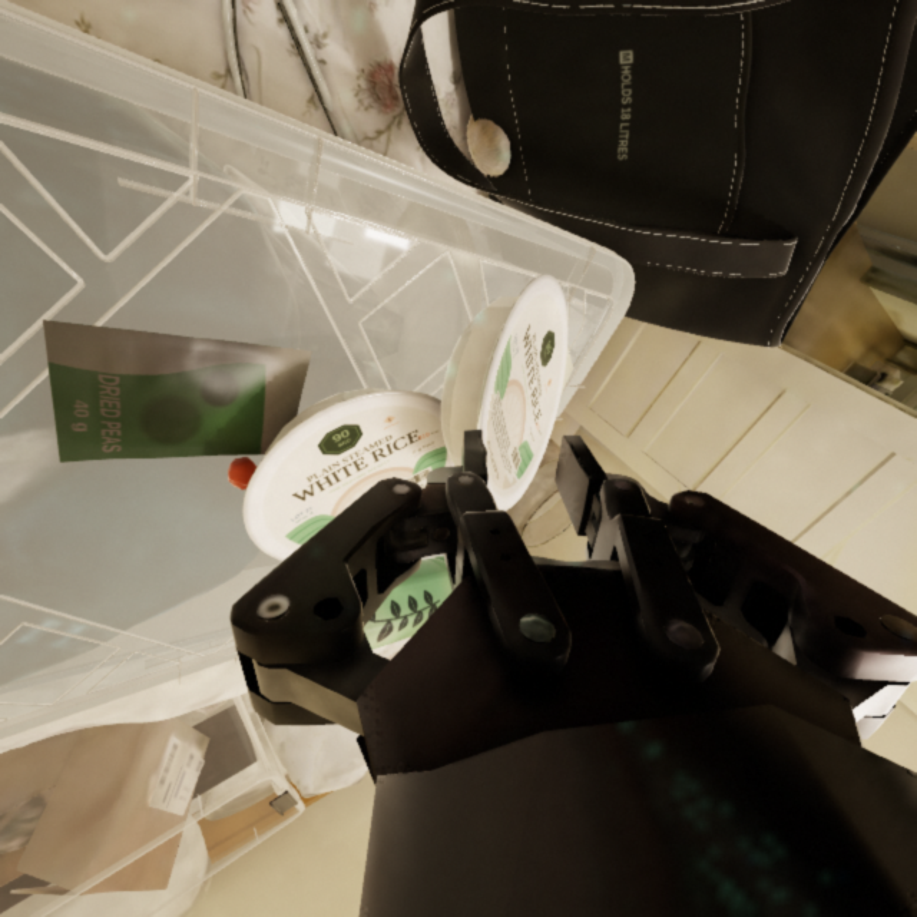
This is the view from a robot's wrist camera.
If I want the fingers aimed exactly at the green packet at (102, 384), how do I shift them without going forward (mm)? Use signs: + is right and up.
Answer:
(-170, 23)
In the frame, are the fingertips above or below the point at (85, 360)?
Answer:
below
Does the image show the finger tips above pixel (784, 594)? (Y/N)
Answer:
Y
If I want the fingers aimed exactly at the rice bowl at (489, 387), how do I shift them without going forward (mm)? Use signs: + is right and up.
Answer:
(-9, 16)
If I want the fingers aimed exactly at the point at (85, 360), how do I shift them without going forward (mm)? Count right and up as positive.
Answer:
(-170, 34)
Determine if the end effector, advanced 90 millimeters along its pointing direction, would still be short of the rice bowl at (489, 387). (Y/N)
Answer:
N
